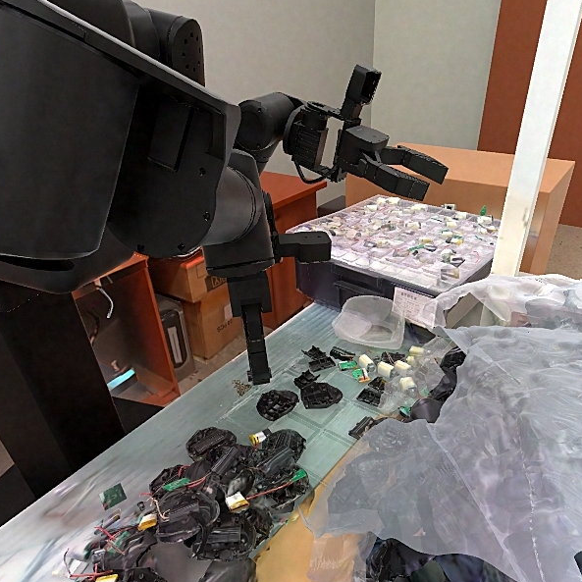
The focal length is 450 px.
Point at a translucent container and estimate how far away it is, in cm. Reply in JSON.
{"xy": [354, 326], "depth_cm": 79.4}
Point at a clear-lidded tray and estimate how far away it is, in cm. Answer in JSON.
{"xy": [417, 235], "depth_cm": 91.2}
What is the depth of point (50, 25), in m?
0.206
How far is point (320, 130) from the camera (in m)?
0.742
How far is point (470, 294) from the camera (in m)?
0.854
